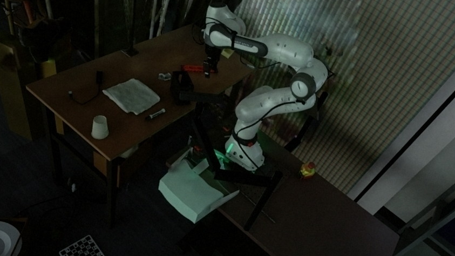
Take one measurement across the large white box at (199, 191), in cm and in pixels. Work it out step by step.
True span ≈ 29.3 cm
Edge pixels: (171, 165), (216, 207)
Apparent span = √((216 − 171)² + (207 − 165)²) = 62 px
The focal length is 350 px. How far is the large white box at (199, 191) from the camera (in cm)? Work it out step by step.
Distance from the camera = focal length × true span ÷ apparent span = 350 × 29.3 ÷ 62 = 165.4 cm
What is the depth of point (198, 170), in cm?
162.1
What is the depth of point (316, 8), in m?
2.18
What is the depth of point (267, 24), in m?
2.44
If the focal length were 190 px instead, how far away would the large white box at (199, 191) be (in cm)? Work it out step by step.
Distance from the camera = focal length × true span ÷ apparent span = 190 × 29.3 ÷ 62 = 89.8 cm
